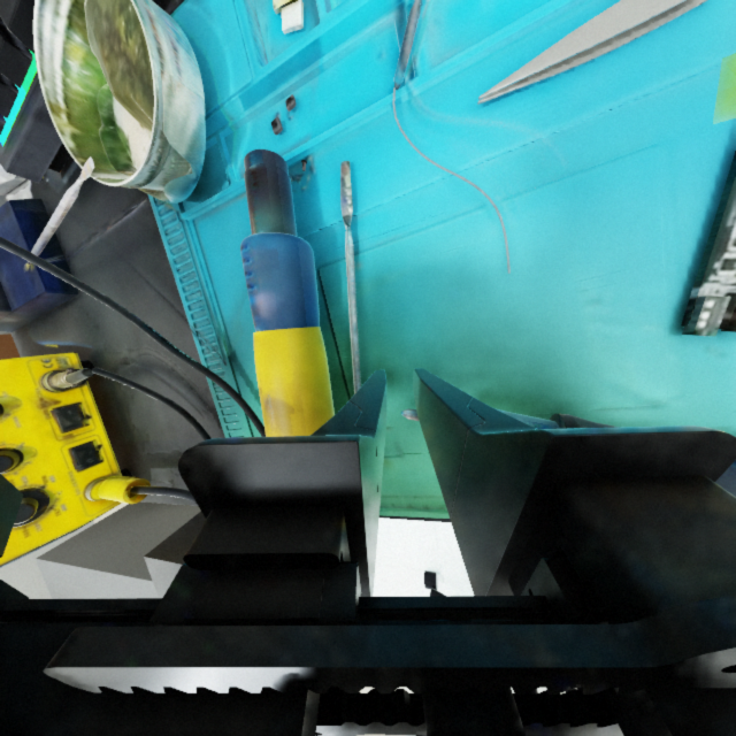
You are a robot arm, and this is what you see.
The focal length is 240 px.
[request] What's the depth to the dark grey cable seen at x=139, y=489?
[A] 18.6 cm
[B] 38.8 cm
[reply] A
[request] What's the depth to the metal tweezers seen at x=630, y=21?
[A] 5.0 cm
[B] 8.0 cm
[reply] B
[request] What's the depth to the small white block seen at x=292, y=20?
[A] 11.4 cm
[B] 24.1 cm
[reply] A
